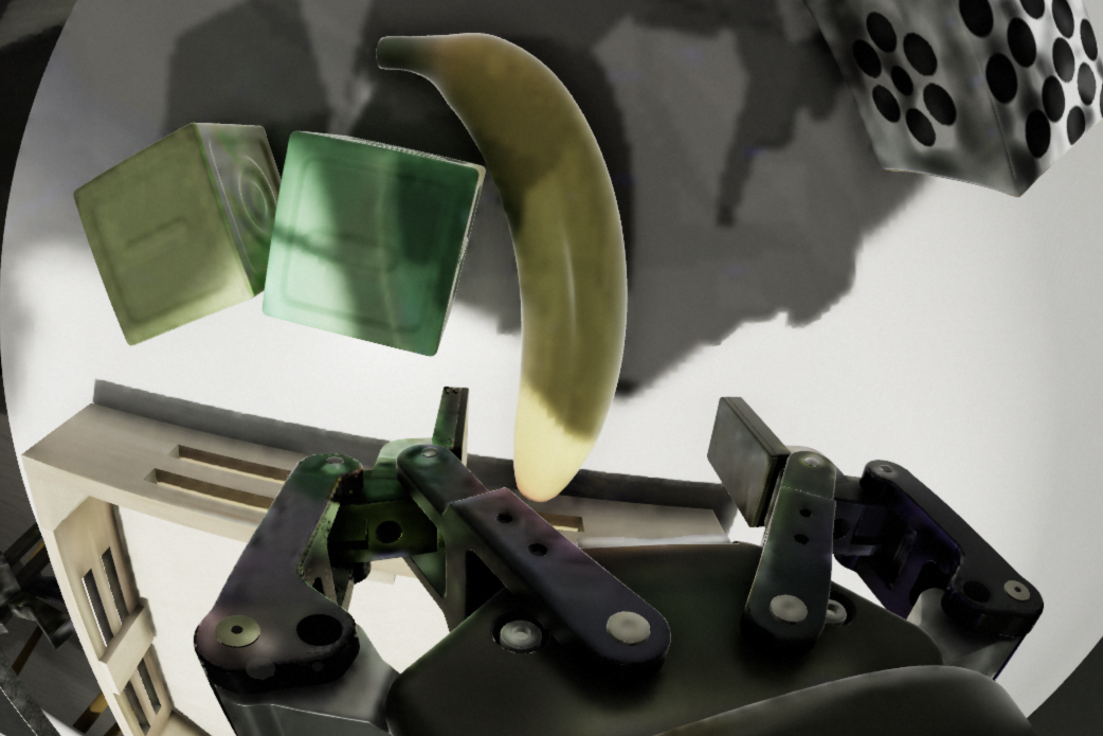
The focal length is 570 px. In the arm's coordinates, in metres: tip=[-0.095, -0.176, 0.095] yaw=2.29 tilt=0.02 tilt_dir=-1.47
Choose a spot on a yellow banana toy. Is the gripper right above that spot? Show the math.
Yellow banana toy: pixel (556, 145)
Spot straight below the gripper: (585, 392)
Gap right in the picture ≈ -0.014 m
Gap up in the picture ≈ 0.075 m
Picture right, in the arm's axes = (cos(yaw), sin(yaw)) = (cos(2.29), sin(2.29)) = (-0.659, 0.752)
Picture up, in the arm's axes = (-sin(yaw), cos(yaw)) = (-0.752, -0.659)
Move = gap right × picture right + gap up × picture up = -0.014 × (-0.659, 0.752) + 0.075 × (-0.752, -0.659) = (-0.047, -0.060) m
New position = tip + move = (-0.095, -0.176) + (-0.047, -0.060) = (-0.142, -0.236) m
Length of the move = √((-0.047)² + (-0.060)²) = 0.076 m
Lined up (within 0.02 m)? 0.076 ≥ 0.02, so no
